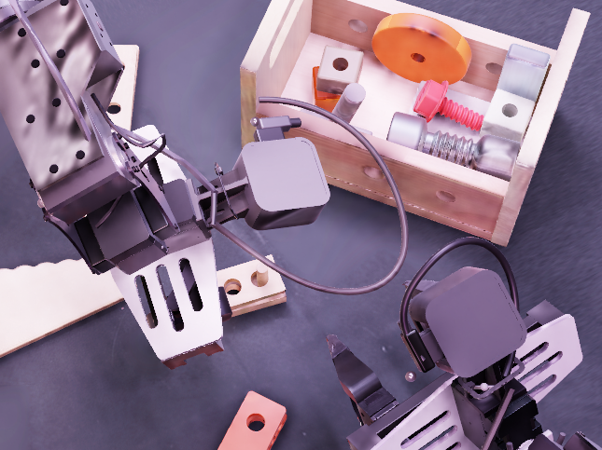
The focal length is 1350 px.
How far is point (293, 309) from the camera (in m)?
0.961
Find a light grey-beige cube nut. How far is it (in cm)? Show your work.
Pixel: (342, 71)
Edge pixels: (335, 94), (344, 48)
Size in the image = sqrt((344 - 335)^2 + (94 - 48)^2) = 47 px
Real size ≈ 3.4 cm
Distance = focal length * real size / size in the image = 1350 * 3.4 / 47 = 97.7 cm
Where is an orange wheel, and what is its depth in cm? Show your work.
Pixel: (413, 34)
Edge pixels: (375, 30), (468, 67)
Size in the image = sqrt((468 - 375)^2 + (67 - 30)^2) = 100 px
Real size ≈ 7.1 cm
Distance = focal length * real size / size in the image = 1350 * 7.1 / 100 = 95.8 cm
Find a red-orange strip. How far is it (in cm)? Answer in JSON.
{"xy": [231, 449], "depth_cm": 90.8}
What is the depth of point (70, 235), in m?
0.754
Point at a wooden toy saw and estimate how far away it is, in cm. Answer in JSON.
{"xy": [0, 313], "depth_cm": 97.0}
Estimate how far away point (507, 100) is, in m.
0.965
